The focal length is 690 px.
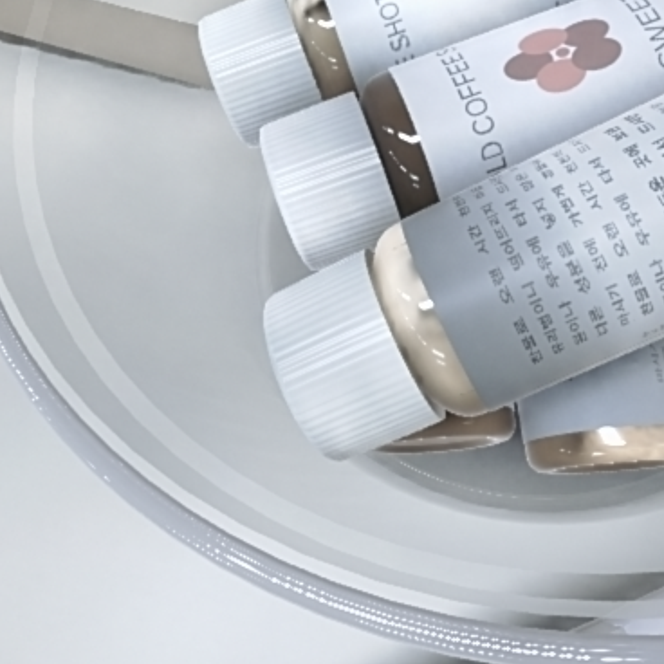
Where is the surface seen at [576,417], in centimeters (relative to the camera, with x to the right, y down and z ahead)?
(3.1, 1.0, 9.0)

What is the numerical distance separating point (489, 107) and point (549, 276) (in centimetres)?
2.3

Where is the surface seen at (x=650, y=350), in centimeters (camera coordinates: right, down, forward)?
(4.1, 0.2, 9.0)

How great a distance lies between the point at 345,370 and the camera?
7.3 centimetres

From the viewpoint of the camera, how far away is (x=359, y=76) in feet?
0.30

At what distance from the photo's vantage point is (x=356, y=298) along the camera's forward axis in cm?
7.4

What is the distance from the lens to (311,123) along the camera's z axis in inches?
3.27

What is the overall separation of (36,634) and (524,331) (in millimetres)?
102

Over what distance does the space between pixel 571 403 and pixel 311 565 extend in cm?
5.2

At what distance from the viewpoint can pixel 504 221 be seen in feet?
0.23

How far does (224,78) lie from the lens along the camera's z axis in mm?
91

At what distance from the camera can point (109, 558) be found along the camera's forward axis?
127 millimetres

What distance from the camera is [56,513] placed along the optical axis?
0.432 feet

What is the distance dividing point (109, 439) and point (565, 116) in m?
0.10
